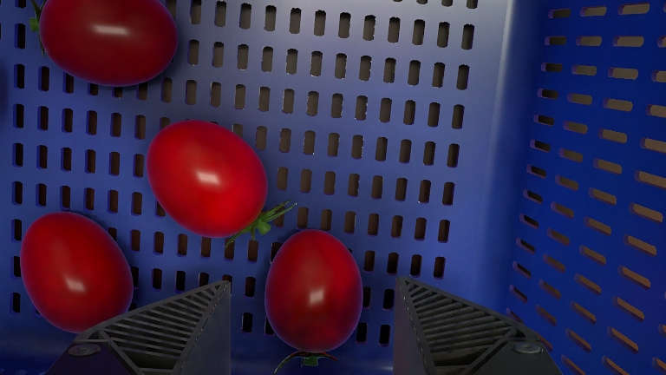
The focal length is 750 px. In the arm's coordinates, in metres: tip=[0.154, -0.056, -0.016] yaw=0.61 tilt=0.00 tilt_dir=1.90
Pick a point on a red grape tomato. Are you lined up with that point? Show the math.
Red grape tomato: pixel (185, 154)
Spot straight below the gripper: (314, 305)
Gap right in the image ≈ -0.035 m
Gap up in the image ≈ 0.043 m
Image right, in the arm's axes = (cos(yaw), sin(yaw)) = (cos(0.61), sin(0.61)) = (0.820, 0.573)
Image up, in the arm's axes = (-sin(yaw), cos(yaw)) = (-0.573, 0.820)
Move = gap right · image right + gap up · image up = -0.035 · (0.820, 0.573) + 0.043 · (-0.573, 0.820) = (-0.053, 0.015) m
New position = tip + move = (0.154, -0.056) + (-0.053, 0.015) = (0.101, -0.041) m
Length of the move = √((-0.053)² + 0.015²) = 0.055 m
Lined up (within 0.02 m)? 0.055 ≥ 0.02, so no
